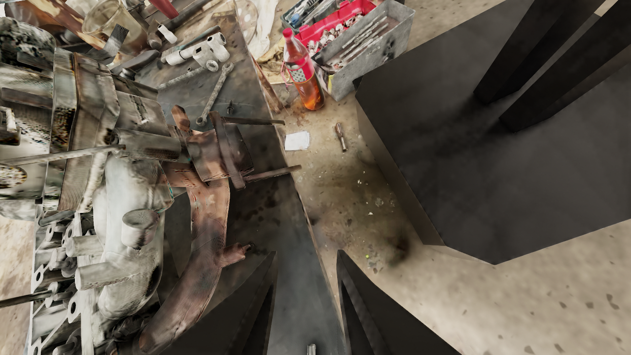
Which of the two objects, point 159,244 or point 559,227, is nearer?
point 159,244

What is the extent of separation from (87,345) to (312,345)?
0.191m

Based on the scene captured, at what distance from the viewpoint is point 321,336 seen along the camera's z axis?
0.196m

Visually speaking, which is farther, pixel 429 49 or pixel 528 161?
pixel 429 49

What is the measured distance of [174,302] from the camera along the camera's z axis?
171mm

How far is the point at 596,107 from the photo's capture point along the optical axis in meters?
0.413

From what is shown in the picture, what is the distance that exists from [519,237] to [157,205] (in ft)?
1.962

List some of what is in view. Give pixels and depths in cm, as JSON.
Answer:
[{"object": "cola bottle", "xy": [304, 76], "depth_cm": 73.6}, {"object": "folded white paper", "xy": [297, 141], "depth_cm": 87.8}, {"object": "silver wrench", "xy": [206, 110], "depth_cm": 35.3}]

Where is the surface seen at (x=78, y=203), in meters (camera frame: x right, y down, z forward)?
(-0.206, 0.022, 0.163)

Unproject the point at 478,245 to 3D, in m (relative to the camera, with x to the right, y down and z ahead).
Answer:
(0.344, 0.144, 0.396)

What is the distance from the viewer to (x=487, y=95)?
462mm

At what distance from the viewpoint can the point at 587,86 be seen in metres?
0.330

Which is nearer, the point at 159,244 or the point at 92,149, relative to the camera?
the point at 92,149

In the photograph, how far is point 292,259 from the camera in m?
0.230

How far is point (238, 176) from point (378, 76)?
577 mm

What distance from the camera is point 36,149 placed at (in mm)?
128

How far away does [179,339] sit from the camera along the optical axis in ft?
0.151

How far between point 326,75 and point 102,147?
0.806 metres
